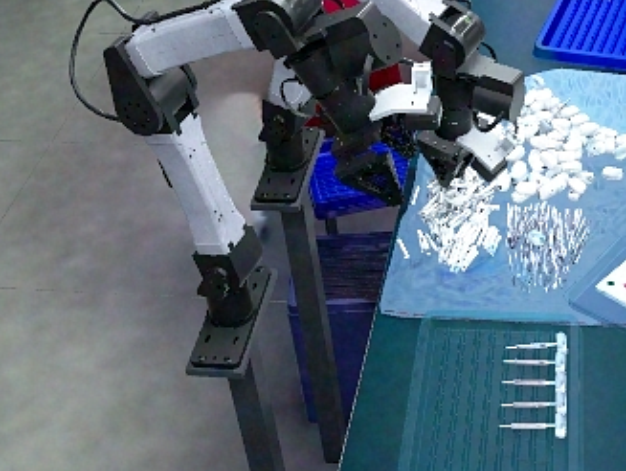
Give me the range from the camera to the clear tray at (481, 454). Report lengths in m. 1.43
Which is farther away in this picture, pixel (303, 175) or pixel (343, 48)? pixel (303, 175)
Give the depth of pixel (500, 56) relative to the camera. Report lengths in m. 2.14
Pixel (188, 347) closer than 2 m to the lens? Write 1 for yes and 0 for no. 0
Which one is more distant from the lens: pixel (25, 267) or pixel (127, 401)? pixel (25, 267)
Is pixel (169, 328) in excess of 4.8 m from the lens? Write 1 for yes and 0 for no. 0
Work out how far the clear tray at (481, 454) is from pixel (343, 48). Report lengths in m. 0.54
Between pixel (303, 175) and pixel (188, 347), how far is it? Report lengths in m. 0.93
